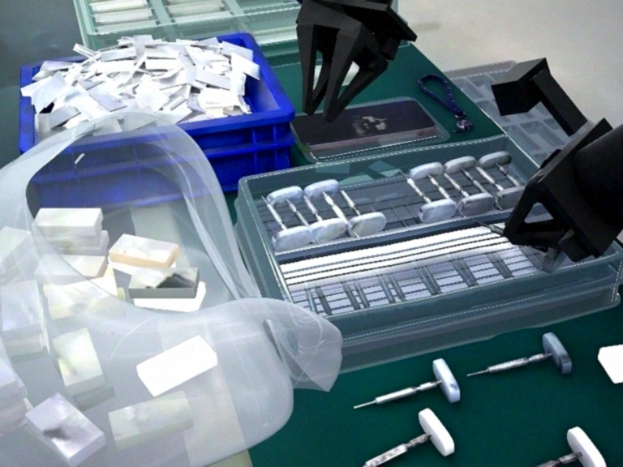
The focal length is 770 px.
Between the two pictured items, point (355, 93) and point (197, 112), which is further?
point (197, 112)

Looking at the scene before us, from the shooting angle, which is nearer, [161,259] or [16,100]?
[161,259]

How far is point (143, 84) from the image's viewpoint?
0.81 m

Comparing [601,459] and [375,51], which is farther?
[375,51]

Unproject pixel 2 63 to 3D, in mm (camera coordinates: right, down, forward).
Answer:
(-450, -247, 1121)

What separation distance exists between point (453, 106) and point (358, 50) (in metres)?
0.34

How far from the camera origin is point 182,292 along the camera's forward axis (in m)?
0.67

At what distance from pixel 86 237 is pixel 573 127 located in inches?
17.14

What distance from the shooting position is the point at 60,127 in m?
0.81

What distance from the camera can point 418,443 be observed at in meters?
0.56

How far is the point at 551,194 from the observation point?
52.1 centimetres

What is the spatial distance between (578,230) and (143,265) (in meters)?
0.39

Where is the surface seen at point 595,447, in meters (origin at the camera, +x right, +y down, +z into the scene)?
(0.200, 0.151, 0.542)

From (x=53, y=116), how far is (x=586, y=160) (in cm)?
54.4

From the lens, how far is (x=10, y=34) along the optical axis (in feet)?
3.96

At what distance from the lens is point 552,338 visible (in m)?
0.63

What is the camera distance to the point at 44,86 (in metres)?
0.83
